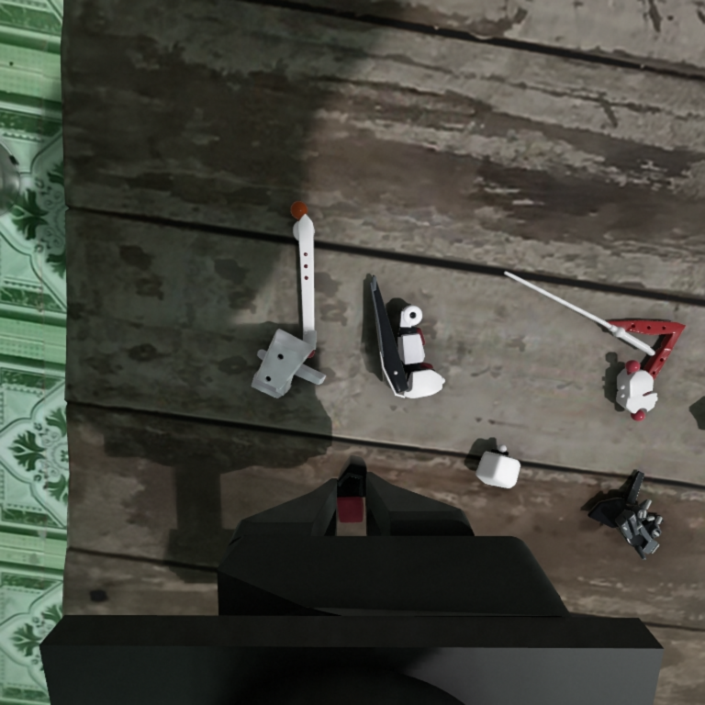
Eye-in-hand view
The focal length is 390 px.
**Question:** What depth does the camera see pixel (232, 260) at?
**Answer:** 7.4 in

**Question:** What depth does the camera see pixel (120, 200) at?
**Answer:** 7.1 in

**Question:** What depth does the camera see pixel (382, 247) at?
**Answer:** 7.3 in

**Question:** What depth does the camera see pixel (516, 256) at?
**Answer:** 7.4 in

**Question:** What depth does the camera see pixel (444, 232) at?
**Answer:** 7.3 in

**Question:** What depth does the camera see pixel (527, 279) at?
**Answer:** 7.5 in

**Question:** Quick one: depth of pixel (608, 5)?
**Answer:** 6.6 in

